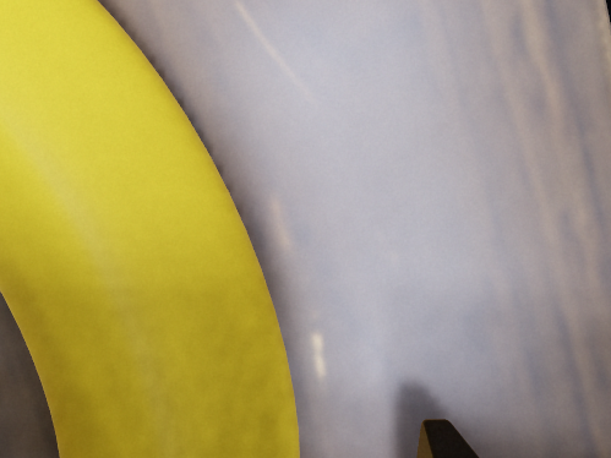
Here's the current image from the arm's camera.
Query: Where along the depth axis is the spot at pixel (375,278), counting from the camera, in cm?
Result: about 15 cm
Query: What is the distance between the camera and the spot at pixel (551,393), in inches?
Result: about 6 in
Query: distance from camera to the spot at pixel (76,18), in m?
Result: about 0.12 m
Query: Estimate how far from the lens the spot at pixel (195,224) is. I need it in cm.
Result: about 12 cm
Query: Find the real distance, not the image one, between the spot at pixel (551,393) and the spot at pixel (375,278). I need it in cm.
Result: about 4 cm
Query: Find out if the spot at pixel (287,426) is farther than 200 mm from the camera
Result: no
